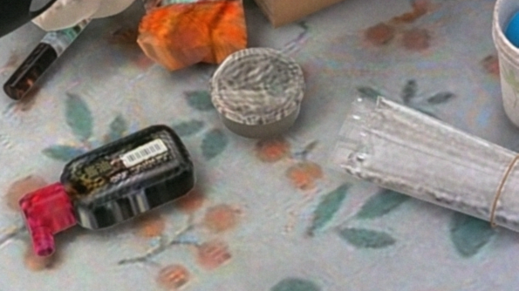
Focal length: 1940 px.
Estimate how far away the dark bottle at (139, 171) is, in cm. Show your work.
Physical size ≈ 7.8 cm
Edge pixels: (70, 201), (188, 152)
Apparent size = √((188 - 70)² + (201 - 152)²) = 128 px
Distance from the camera = focal length · physical size / apparent size = 1940 · 7.8 / 128 = 118.2 cm
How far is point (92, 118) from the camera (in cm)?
123.8
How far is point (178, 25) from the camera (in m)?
1.228
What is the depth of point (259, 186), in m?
1.192
